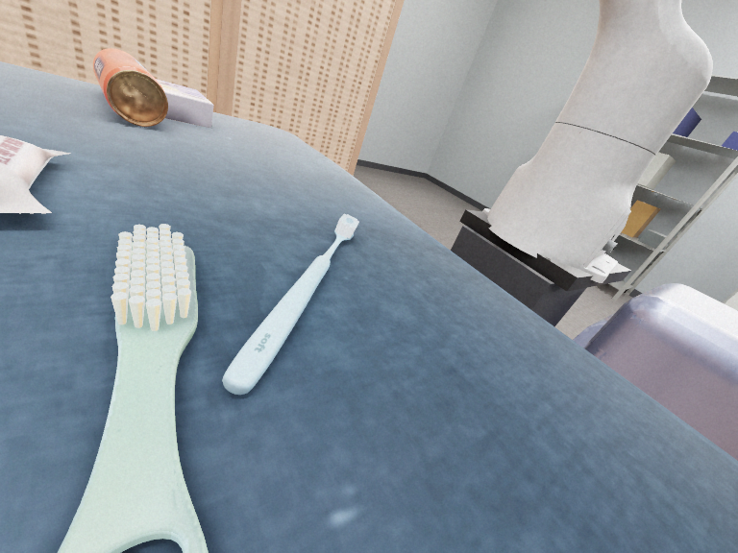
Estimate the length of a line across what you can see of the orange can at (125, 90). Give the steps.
Physical size ≈ 5.3 cm
Edges: (110, 105), (146, 70)
Apparent size = √((146 − 110)² + (105 − 70)²) = 50 px
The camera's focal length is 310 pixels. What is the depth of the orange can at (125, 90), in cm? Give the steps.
Depth = focal length × physical size / apparent size = 310 × 5.3 / 50 = 32.9 cm
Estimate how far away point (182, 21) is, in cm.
68.0
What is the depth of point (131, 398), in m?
0.097
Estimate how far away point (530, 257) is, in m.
0.372
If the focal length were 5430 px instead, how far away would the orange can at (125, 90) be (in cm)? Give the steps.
Depth = focal length × physical size / apparent size = 5430 × 5.3 / 50 = 575.6 cm
